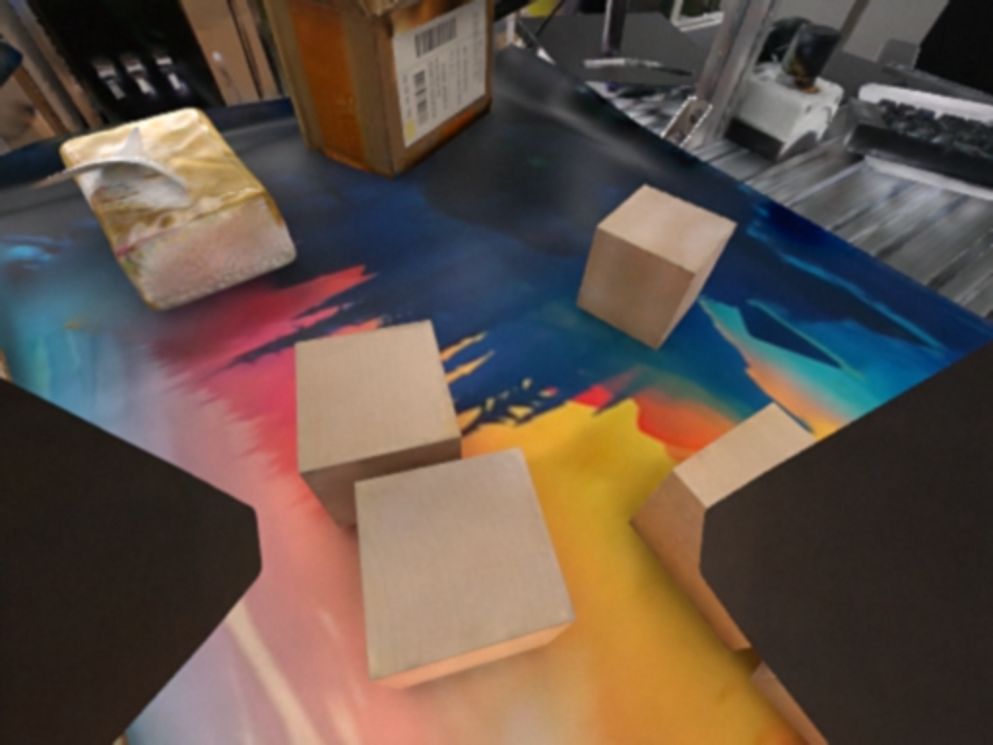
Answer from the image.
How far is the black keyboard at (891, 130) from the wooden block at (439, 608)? 55.0cm
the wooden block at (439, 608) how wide 5.8cm
